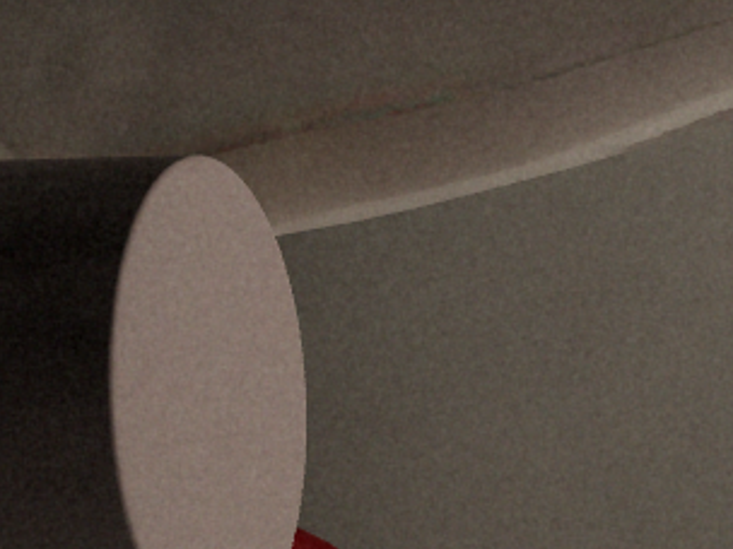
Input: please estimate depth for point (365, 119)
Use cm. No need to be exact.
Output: Approximately 23cm.
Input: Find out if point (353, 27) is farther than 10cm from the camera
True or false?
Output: true
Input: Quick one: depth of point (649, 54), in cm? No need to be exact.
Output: 22cm from the camera.
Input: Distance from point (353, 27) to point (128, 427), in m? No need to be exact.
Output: They're about 0.11m apart.
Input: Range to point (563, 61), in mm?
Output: Looks like 223mm.
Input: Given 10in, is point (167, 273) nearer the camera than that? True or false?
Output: true
